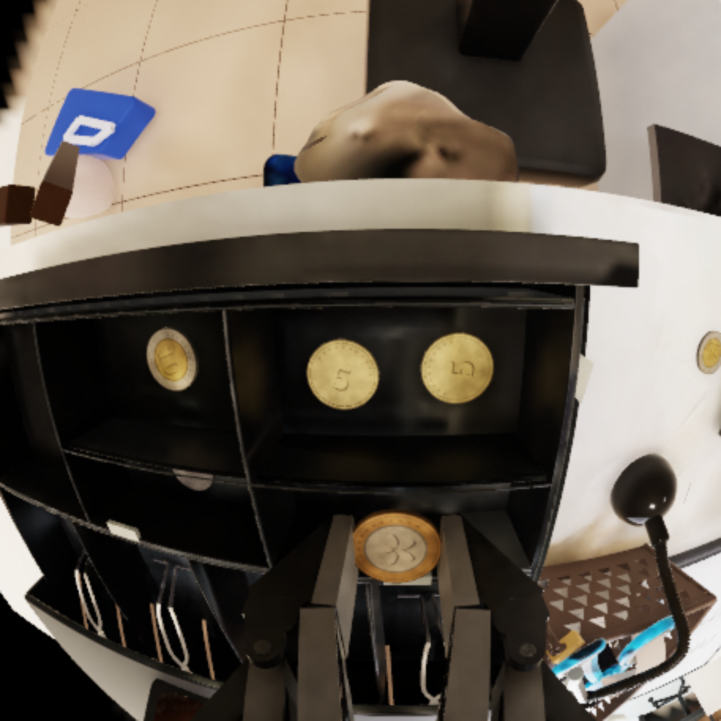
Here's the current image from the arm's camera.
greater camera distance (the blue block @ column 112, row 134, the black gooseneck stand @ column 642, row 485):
the blue block
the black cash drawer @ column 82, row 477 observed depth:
13.2 cm
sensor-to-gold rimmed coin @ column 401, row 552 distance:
10.6 cm
